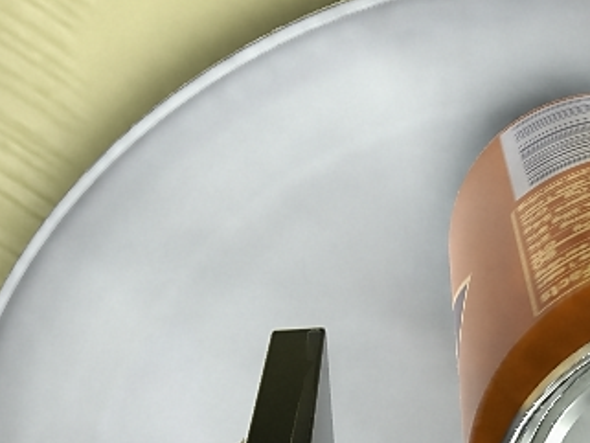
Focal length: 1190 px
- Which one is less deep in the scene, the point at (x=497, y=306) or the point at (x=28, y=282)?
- The point at (x=497, y=306)
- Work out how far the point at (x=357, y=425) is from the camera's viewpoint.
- 25.2 centimeters
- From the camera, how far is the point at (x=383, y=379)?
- 24.9 centimeters
